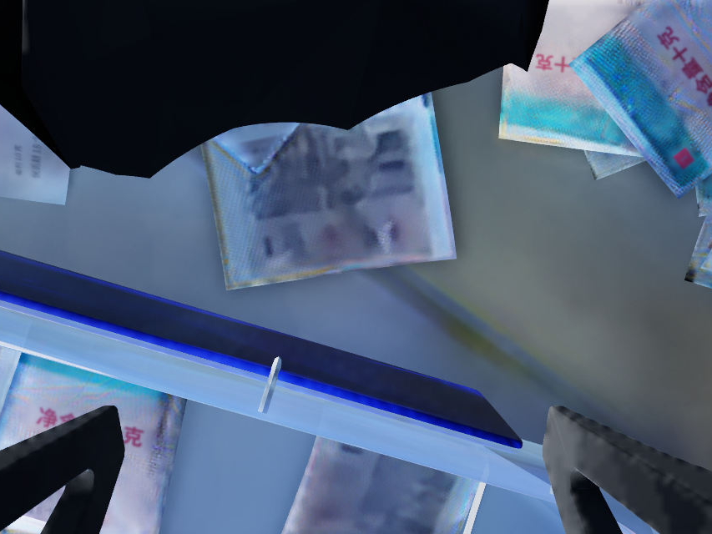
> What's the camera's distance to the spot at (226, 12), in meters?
0.018 metres.
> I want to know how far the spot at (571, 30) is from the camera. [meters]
0.253 metres.
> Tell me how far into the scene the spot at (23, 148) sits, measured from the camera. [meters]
0.235 metres.
